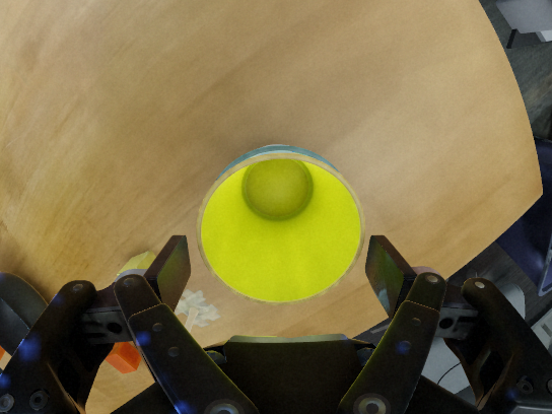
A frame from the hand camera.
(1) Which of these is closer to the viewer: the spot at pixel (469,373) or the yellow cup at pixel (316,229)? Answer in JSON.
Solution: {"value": "spot at pixel (469,373)"}
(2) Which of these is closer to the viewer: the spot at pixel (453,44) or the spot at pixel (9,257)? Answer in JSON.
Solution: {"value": "spot at pixel (453,44)"}
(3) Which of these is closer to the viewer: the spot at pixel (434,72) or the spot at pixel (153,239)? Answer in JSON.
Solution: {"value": "spot at pixel (434,72)"}
